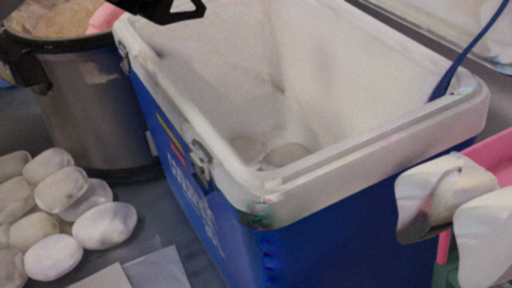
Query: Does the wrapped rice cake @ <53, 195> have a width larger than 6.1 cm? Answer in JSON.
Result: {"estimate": true}
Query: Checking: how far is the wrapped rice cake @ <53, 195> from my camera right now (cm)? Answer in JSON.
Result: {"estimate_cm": 94.3}
